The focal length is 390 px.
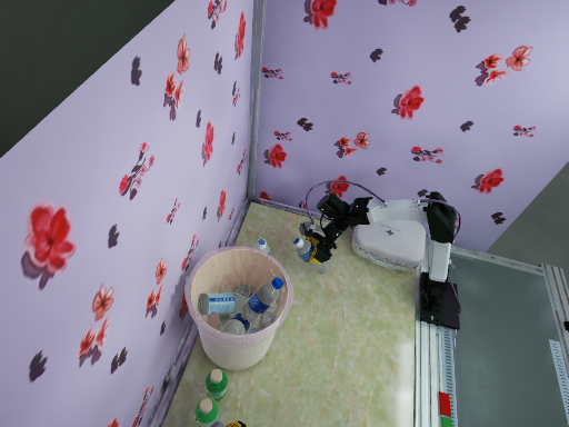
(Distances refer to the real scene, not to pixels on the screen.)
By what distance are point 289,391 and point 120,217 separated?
2.578 feet

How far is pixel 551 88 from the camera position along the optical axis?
1.085m

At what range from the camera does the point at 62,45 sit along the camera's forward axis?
1.915 meters

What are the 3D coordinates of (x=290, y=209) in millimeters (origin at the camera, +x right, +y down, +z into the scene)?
(26, -17, 1666)

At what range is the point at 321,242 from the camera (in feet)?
4.128

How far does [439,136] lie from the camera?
127.4 centimetres

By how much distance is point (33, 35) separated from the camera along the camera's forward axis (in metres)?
1.727

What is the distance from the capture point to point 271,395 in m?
1.135

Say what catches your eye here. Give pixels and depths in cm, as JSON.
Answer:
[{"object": "container", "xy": [205, 279], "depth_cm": 108.6}, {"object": "clear plastic bottle", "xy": [306, 254], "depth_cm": 128.8}]

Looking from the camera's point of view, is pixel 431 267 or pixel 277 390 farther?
pixel 431 267

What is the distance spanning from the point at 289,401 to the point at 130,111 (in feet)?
3.036

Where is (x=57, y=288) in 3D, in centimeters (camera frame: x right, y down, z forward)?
(-29.9, 9.9, 50.9)

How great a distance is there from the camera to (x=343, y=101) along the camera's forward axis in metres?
1.258

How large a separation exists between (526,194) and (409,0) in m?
0.798

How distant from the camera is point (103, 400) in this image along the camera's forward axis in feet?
2.447

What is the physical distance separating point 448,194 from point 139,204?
3.775 ft

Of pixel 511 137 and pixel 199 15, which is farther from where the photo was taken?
pixel 511 137

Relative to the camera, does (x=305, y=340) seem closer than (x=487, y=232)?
Yes
